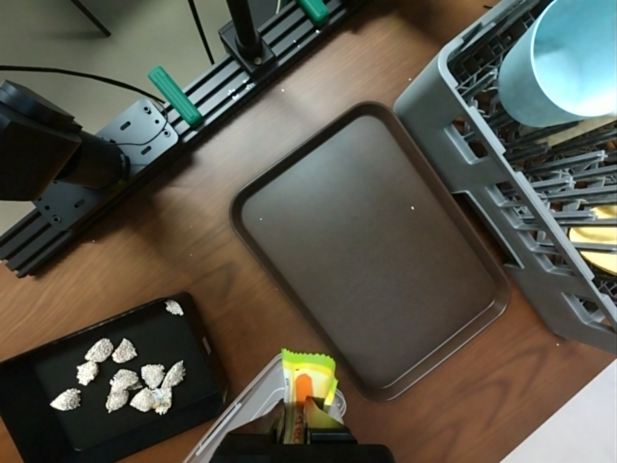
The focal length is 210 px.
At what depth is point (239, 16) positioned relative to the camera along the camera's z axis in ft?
0.753

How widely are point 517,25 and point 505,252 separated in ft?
1.184

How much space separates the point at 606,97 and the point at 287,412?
1.401 ft

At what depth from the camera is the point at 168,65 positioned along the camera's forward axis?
1.017 metres

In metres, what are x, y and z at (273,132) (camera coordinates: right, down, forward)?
(-0.054, -0.153, 0.320)

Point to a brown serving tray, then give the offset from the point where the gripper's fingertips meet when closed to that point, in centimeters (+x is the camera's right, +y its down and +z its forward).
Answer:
[377,254], offset (12.0, -9.3, 17.8)

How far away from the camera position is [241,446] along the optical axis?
0.274ft

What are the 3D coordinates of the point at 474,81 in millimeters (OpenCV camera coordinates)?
(255, -231, 318)

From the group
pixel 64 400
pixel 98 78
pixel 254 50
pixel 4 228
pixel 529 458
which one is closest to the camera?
pixel 98 78

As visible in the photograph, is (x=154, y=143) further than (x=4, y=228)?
No

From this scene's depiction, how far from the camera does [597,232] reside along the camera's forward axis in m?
0.321

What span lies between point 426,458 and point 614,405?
0.311m

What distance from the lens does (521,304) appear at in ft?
1.165

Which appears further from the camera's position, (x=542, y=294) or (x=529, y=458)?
(x=529, y=458)

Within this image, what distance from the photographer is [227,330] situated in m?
0.328

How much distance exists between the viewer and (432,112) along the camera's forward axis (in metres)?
0.270

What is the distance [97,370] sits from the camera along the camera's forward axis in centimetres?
30.8

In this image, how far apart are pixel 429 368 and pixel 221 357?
333 millimetres
